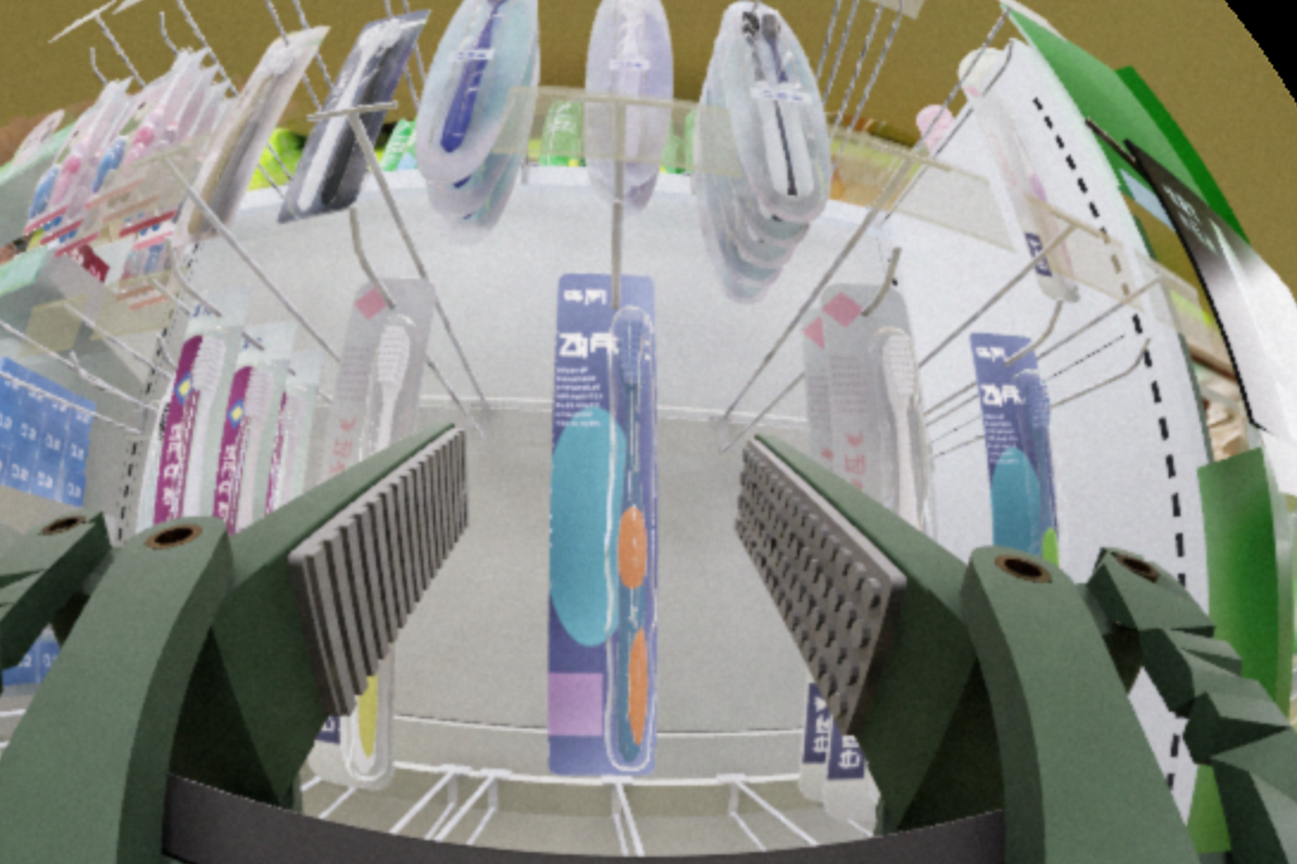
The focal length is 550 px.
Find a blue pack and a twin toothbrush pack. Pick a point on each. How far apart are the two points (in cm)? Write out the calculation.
Blue pack: at (600, 367), depth ≈ 23.3 cm
Twin toothbrush pack: at (786, 79), depth ≈ 26.1 cm
Gap in the image plane ≈ 23.9 cm
Depth gap = 26.1 − 23.3 = 2.8 cm
Straight-line distance = √(gap in the image plane² + depth gap²) = √(23.9² + 2.8²) = 24.1 cm
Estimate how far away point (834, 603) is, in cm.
6.3
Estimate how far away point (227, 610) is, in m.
0.040
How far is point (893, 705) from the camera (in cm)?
5.1
